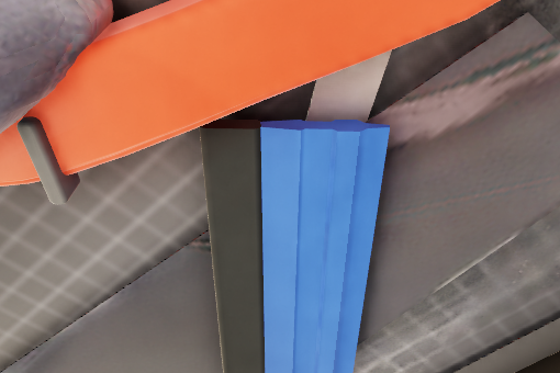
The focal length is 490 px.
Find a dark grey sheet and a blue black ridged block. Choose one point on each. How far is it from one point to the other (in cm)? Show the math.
Dark grey sheet: at (517, 120), depth ≈ 11.5 cm
Blue black ridged block: at (324, 199), depth ≈ 11.9 cm
Difference across the image ≈ 4.9 cm
Depth difference = 11.9 - 11.5 = 0.4 cm
Straight-line distance = sqrt(difference across the image^2 + depth difference^2) = sqrt(4.9^2 + 0.4^2) = 4.9 cm
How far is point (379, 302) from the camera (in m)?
0.15
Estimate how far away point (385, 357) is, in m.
0.17
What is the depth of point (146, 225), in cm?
13.5
